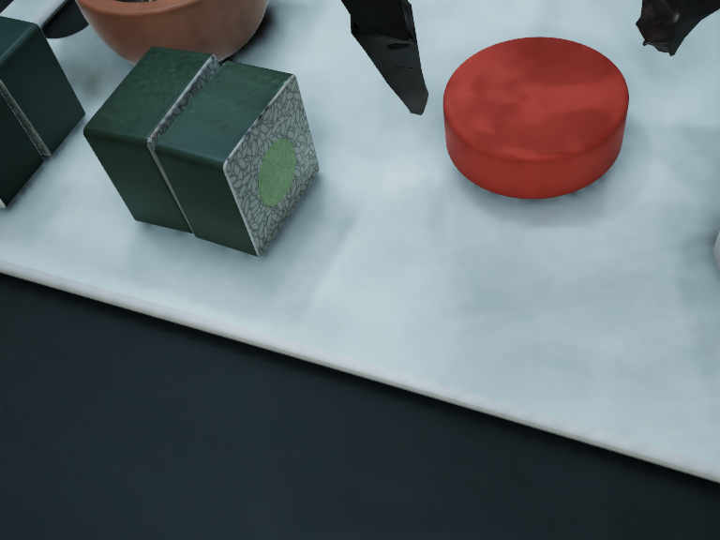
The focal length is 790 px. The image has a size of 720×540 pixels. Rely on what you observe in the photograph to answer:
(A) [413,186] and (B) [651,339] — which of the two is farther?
(A) [413,186]

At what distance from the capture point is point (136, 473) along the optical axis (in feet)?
0.63

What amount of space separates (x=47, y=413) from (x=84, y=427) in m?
0.01

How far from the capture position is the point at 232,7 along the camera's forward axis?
10.01 inches

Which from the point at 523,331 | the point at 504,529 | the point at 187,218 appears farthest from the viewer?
the point at 187,218

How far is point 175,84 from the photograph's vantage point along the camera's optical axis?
21.0 cm

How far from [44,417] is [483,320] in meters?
0.12

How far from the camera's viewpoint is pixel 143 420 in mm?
201

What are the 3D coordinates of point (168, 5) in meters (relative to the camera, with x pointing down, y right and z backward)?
(-0.082, -0.059, -0.245)

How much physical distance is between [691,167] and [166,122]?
0.14 m

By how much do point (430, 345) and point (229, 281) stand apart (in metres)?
0.06

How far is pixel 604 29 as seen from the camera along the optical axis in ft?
0.84

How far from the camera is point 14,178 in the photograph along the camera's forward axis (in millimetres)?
244

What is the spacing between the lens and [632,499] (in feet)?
0.56

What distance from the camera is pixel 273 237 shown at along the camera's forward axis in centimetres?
22.1

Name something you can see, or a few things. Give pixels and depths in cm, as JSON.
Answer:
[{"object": "short red cylinder", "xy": [547, 117], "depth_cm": 21.1}, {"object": "sushi roll", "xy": [207, 150], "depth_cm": 19.3}]

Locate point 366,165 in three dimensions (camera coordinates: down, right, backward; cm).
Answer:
(-3.1, 0.2, -23.5)

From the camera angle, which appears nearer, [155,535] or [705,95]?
[155,535]
